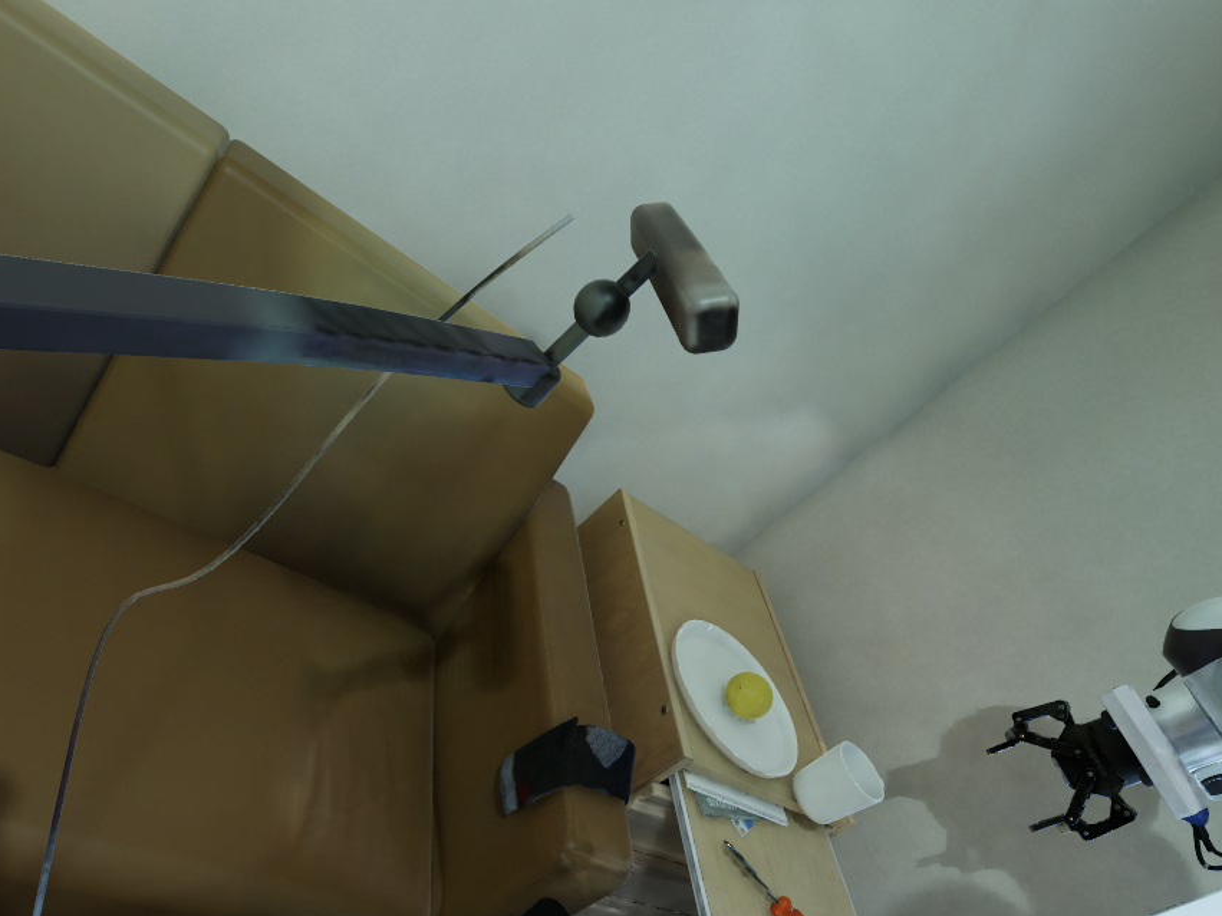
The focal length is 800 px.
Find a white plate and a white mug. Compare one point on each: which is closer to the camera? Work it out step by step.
White plate: pixel (707, 646), depth ≈ 125.4 cm
White mug: pixel (843, 793), depth ≈ 110.5 cm
Depths: 110.5 < 125.4
Closer to the camera: white mug
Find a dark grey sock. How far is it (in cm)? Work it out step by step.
Position in the image: (613, 770)
Edges: (501, 768), (635, 757)
Size in the image = √((635 - 501)² + (768 - 757)²) = 134 px
Actual size ≈ 16.3 cm
Distance = focal length × actual size / size in the image = 800 × 16.3 / 134 = 97.3 cm
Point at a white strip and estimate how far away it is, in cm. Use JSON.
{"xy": [697, 780], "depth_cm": 107.2}
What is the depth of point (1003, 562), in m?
1.338
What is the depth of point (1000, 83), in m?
1.192
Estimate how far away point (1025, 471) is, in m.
1.374
